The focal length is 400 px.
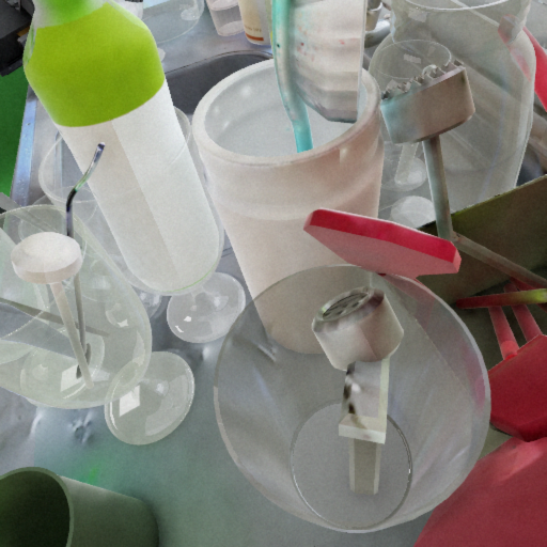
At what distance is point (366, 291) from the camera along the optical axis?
0.556 ft

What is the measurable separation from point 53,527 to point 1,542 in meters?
0.038

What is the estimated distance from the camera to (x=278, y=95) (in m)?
0.245

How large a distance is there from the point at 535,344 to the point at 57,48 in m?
0.260

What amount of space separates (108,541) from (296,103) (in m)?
0.252

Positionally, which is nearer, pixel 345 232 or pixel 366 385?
pixel 345 232

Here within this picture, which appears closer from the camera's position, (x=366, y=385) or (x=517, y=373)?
(x=366, y=385)

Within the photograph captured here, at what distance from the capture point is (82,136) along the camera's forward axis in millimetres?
197

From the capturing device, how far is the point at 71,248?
0.169 m

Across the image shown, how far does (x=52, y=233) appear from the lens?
0.566 feet

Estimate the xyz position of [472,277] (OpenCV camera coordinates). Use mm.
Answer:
(156, 3, 309)

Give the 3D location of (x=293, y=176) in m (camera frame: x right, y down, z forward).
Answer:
(0.009, -0.043, 0.178)

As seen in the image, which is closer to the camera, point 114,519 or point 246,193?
point 246,193

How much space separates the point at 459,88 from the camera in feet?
0.591

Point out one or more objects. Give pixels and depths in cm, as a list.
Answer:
- silver-white utensil (363,350): 15.5 cm
- red spatula (363,251): 13.2 cm
- white scoop (48,263): 16.1 cm

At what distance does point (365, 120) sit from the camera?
180 mm

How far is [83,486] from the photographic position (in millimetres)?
225

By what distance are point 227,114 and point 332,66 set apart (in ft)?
0.329
